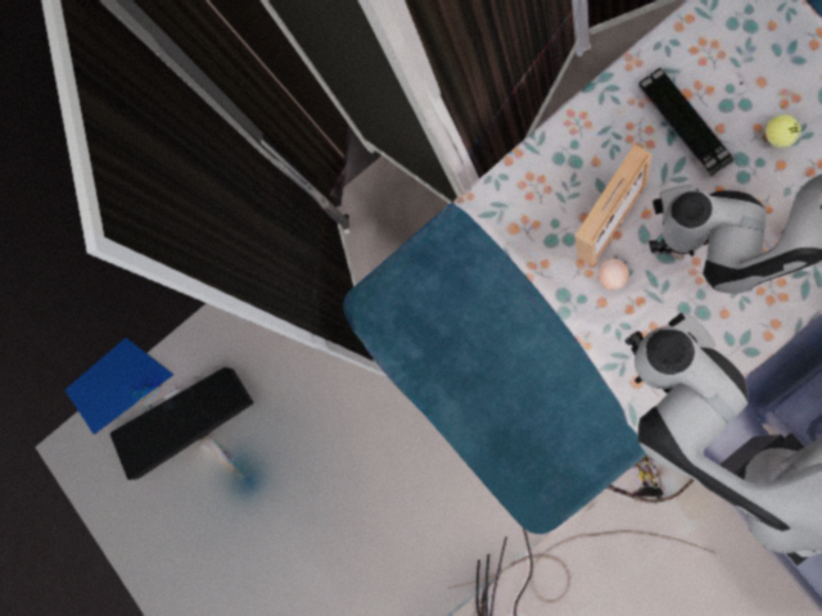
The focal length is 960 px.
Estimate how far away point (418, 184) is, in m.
2.98
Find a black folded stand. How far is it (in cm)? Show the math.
Location: (687, 116)
Opposite edges: (648, 75), (723, 169)
Span in pixels = sqrt((723 - 648)**2 + (169 - 75)**2) = 120 px
Physical span ~ 26.6 cm
Distance = focal length * physical span / span in pixels = 960 * 26.6 / 120 = 212.8 cm
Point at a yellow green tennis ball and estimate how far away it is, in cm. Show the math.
Location: (784, 134)
Opposite edges: (775, 117), (790, 146)
Span in pixels = sqrt((790 - 775)**2 + (146 - 117)**2) = 33 px
Physical span ~ 6.8 cm
Distance = focal length * physical span / span in pixels = 960 * 6.8 / 33 = 197.8 cm
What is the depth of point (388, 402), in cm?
290.2
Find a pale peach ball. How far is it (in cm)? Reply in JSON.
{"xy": [613, 268], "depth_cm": 203.5}
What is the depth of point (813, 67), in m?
2.07
